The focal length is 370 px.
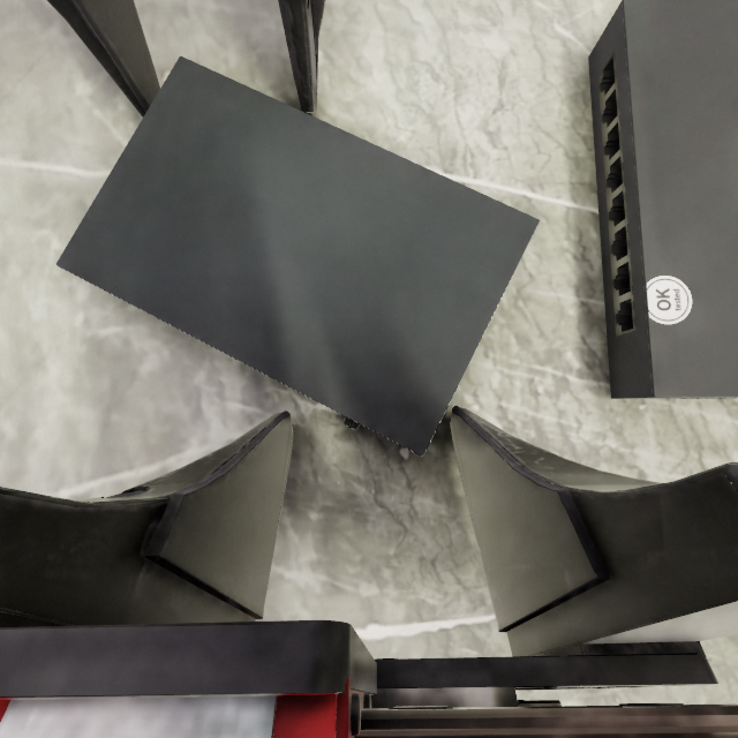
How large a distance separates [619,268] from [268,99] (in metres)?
0.157

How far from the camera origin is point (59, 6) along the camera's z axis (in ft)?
0.424

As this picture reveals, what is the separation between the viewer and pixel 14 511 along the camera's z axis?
42 millimetres

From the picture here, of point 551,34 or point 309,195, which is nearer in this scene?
point 309,195

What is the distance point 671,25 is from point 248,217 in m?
0.180

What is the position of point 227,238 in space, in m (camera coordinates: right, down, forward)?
(-0.054, -0.050, 0.144)

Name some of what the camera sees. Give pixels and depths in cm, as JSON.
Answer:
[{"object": "black flat box", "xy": [333, 221], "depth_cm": 14.3}]

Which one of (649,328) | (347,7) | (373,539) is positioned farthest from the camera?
(347,7)

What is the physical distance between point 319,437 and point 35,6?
0.256 metres

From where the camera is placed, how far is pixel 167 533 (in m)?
0.067

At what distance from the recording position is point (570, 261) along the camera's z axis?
0.164 m

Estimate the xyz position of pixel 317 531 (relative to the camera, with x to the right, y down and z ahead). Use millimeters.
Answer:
(-21, 68, 157)

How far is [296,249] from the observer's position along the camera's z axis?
0.143 m

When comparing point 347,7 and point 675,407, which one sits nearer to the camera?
point 675,407

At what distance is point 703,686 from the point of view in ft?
0.479

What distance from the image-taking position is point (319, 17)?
0.515 ft

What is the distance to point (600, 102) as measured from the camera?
16.3cm

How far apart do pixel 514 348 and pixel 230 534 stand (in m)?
0.129
